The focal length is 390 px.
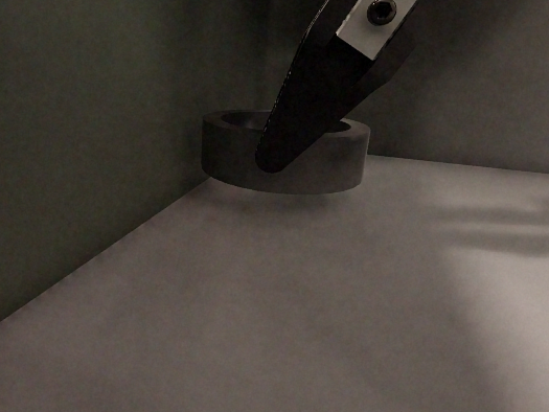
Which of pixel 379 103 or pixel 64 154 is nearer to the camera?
pixel 64 154

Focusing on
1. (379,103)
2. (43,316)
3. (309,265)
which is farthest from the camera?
(379,103)

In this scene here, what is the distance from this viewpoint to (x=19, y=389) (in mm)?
50

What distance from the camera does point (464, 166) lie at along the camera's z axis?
195mm

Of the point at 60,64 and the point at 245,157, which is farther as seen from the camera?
the point at 245,157

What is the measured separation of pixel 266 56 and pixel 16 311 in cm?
16.8

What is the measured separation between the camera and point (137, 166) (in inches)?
3.78

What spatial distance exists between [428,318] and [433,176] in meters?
0.111

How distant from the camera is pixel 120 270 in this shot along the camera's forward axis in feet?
0.260

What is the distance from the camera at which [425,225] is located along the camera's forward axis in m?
0.119

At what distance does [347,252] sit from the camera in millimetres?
97

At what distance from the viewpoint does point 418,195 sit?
5.76 inches

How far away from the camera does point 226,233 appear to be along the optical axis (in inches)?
3.97

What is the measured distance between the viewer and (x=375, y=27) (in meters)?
0.080

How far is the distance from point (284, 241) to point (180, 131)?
0.160ft

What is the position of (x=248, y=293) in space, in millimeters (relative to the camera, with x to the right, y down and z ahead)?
(-5, 17, 76)

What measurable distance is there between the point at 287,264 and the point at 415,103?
140 millimetres

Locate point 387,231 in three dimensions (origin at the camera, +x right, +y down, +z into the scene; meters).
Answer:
(0.030, 0.007, 0.112)

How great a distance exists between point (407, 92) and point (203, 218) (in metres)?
0.133

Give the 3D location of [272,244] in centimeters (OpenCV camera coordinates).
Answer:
(-0.1, 0.9, 9.8)

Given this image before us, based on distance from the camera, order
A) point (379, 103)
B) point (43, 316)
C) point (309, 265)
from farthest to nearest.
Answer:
point (379, 103)
point (309, 265)
point (43, 316)

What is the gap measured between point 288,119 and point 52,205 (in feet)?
0.182

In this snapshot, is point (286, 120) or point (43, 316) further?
point (286, 120)
